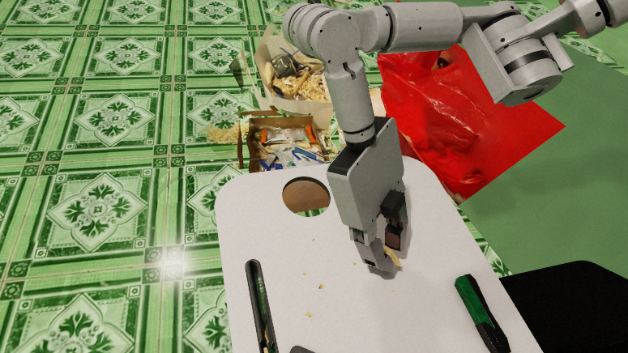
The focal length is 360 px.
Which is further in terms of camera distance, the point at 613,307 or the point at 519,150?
the point at 519,150

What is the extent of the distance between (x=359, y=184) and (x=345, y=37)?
20.7 cm

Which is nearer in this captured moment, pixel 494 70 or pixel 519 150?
pixel 494 70

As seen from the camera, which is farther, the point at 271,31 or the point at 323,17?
the point at 271,31

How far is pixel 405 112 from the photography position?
1.24m

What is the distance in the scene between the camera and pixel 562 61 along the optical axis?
1.830 feet

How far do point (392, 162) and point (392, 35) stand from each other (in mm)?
203

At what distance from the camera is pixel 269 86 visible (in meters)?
1.47

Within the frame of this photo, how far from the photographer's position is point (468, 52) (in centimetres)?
59.8

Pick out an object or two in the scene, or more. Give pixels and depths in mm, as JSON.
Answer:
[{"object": "utility knife", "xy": [478, 315], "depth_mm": 732}]

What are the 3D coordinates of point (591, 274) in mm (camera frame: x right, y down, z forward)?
(698, 243, 976)

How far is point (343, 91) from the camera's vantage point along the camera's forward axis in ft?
1.57

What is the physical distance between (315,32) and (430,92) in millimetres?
941

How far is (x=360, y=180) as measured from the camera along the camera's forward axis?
1.776 ft

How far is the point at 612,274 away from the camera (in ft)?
3.23

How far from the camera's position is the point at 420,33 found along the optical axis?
1.744ft

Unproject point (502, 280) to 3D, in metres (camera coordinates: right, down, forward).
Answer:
(0.457, 0.250, 0.926)

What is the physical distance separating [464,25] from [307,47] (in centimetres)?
27.6
